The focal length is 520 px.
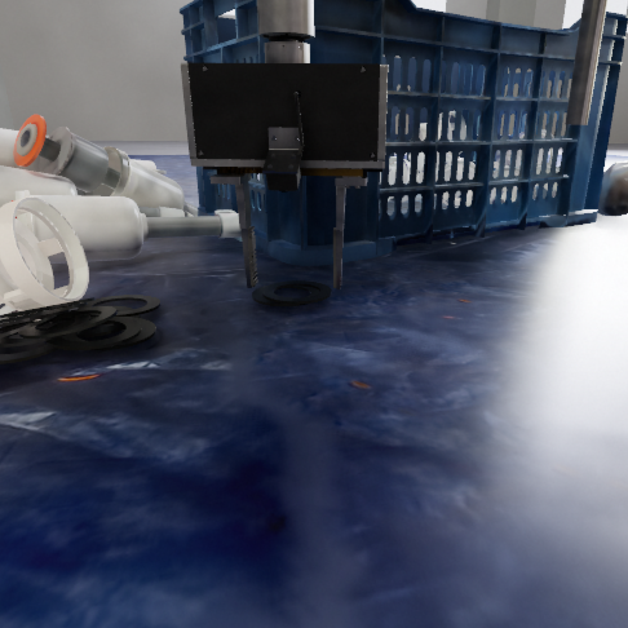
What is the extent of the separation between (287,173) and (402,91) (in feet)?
0.899

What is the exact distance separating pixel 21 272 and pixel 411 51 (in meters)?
0.462

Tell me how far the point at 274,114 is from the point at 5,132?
43.9cm

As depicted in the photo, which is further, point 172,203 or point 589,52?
point 172,203

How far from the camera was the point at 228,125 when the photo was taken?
1.402 feet

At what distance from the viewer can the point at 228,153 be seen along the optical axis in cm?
43.5

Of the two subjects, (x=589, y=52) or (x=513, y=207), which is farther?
(x=513, y=207)

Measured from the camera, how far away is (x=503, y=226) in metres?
0.752

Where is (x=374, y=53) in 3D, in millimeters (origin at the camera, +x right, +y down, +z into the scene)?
(65, -280, 562)

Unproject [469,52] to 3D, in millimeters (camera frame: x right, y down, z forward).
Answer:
(190, -319, 629)

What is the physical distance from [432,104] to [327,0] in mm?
174

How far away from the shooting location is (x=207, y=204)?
2.701 feet

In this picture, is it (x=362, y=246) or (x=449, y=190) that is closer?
(x=362, y=246)

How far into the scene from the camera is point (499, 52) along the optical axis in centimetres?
63.4

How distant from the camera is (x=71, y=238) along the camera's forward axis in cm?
44.9

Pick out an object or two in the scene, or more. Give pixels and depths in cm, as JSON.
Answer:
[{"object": "stacked rubber ring", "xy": [31, 323], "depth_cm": 37.3}]

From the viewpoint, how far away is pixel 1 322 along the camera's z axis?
0.371 m

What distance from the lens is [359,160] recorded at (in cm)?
42.4
